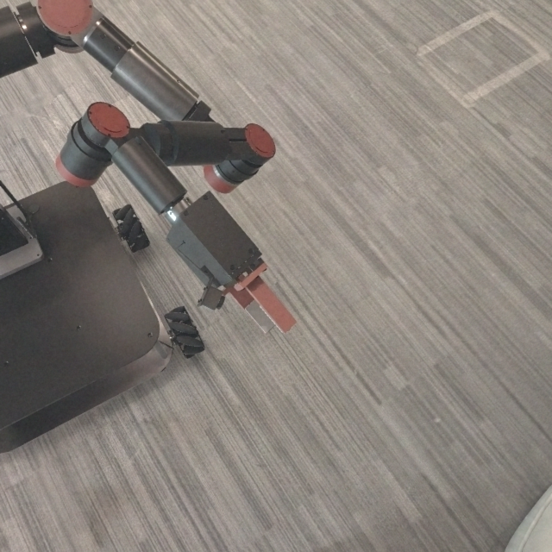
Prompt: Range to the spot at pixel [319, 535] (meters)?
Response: 1.42

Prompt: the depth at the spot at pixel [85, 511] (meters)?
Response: 1.45

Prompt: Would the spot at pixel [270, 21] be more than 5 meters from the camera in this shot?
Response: No.

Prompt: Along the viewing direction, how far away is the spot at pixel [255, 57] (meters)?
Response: 2.17

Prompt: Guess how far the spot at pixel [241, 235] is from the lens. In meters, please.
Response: 0.56

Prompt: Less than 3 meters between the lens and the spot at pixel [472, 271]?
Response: Yes.

